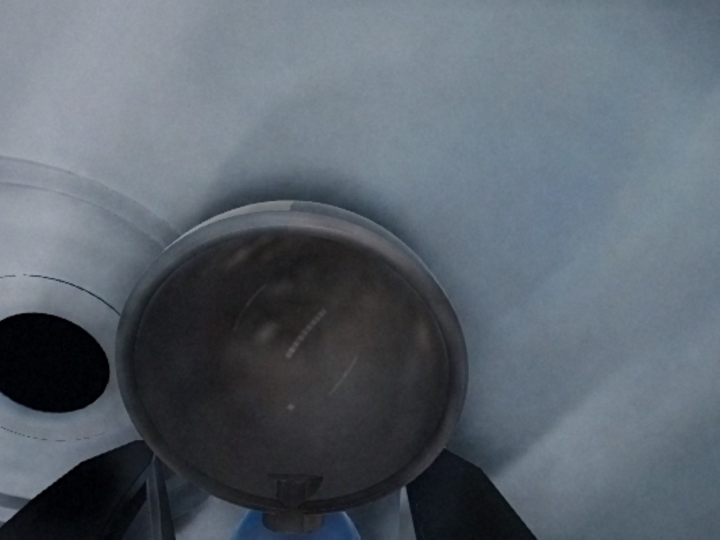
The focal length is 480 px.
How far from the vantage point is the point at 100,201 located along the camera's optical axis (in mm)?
61

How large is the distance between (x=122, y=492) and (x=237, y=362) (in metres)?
0.02

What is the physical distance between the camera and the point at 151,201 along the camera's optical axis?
6.0 centimetres

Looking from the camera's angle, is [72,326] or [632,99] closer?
[632,99]

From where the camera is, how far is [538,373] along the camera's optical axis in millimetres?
78

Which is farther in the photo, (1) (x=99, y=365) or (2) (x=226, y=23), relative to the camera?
(1) (x=99, y=365)

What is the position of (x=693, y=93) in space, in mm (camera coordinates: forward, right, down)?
(64, 43, -23)

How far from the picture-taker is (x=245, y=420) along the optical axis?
0.06 meters

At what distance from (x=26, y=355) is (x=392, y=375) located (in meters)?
0.07

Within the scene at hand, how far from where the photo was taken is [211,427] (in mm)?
60

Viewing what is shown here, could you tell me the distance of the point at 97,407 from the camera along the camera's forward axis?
75 mm

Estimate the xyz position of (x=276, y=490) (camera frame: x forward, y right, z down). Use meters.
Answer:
(0.058, -0.010, 0.027)

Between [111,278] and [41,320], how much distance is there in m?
0.03

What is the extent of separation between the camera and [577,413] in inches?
3.23

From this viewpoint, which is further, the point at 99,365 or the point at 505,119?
the point at 99,365

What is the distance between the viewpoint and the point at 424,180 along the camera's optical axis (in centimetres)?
6.4

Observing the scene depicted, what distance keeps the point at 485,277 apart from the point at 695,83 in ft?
0.12
